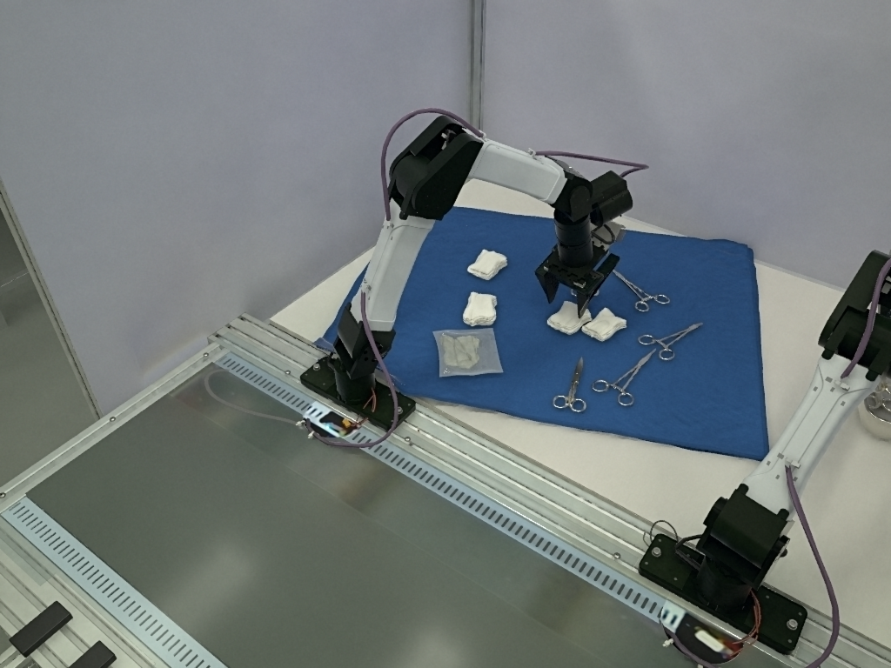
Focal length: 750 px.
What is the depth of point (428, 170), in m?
1.017
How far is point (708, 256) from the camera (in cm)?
154.1
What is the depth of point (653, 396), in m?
1.234
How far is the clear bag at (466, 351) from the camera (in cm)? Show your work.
Actual size ≈ 10.4 cm
Opposite edges: (438, 354), (496, 348)
Size in the image = sqrt((496 - 438)^2 + (354 - 348)^2) = 58 px
Distance = focal length * actual size / size in the image = 750 * 10.4 / 58 = 134.5 cm
